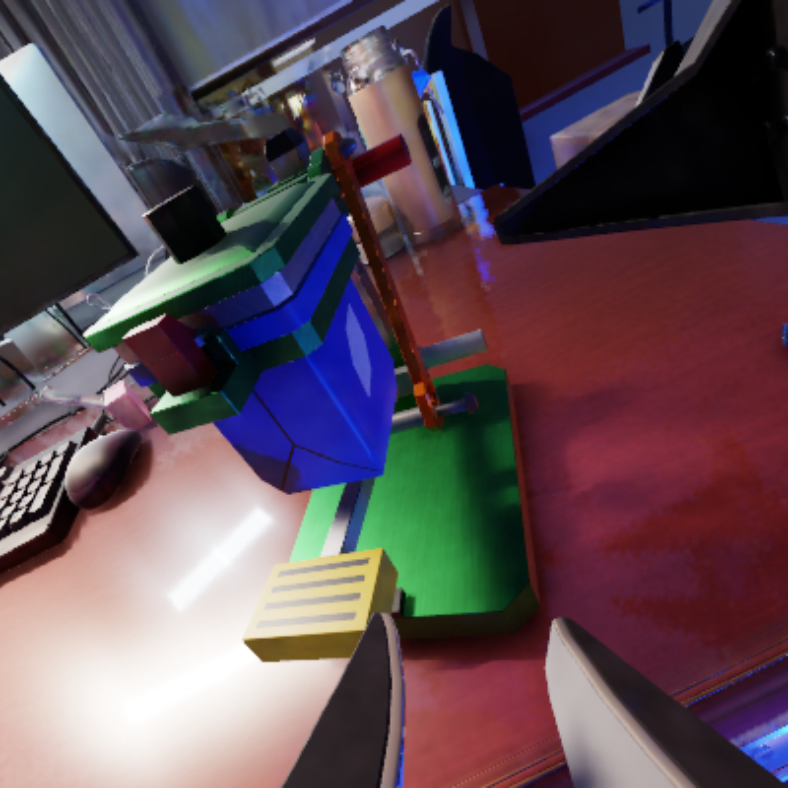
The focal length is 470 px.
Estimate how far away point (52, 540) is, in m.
0.366
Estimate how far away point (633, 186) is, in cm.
13.7
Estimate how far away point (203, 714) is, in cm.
20.0
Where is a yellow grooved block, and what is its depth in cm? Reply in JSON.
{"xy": [331, 623], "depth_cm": 12.8}
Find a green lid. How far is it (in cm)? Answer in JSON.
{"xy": [225, 253], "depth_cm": 11.4}
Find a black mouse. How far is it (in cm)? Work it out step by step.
Location: (93, 487)
Edge pixels: (78, 506), (116, 431)
Size in the image = sqrt((116 - 78)**2 + (506 - 431)**2) = 84 px
Actual size ~ 7.4 cm
Distance from the camera = focal length * actual size / size in the image = 470 * 7.4 / 84 = 41.4 cm
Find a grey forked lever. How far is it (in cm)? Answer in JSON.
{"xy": [351, 495], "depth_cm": 17.6}
